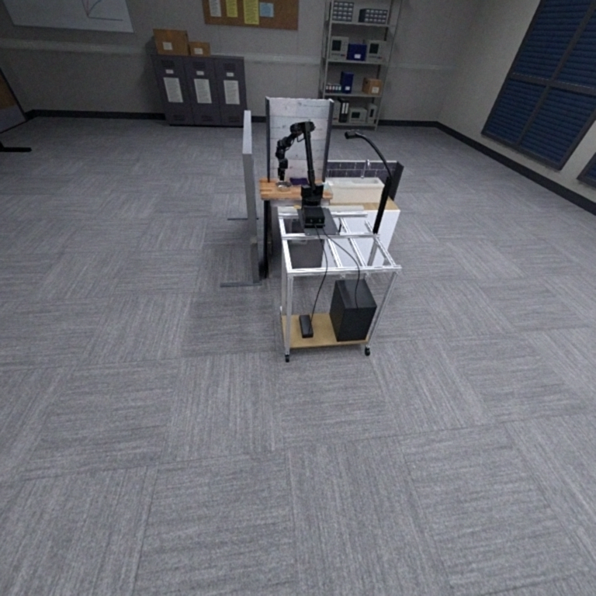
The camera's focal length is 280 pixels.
The distance between the lens and the spot at [158, 466] is 1103 mm.
The camera sees the spot at [215, 303] at a depth of 1755 mm.
The straight-line distance between the spot at [582, 500] and the spot at [467, 393] is 512 mm.
The spot at [582, 500] sits 1092 mm from the camera.
The range from the camera to the spot at [271, 479] is 1092 mm.
Seen from the camera, the spot at [39, 265] lies at a depth of 1936 mm.
Seen from the camera, the spot at [188, 493] lies at a depth of 1046 mm.
The spot at [467, 393] lies at roughly 1397 mm from the camera.
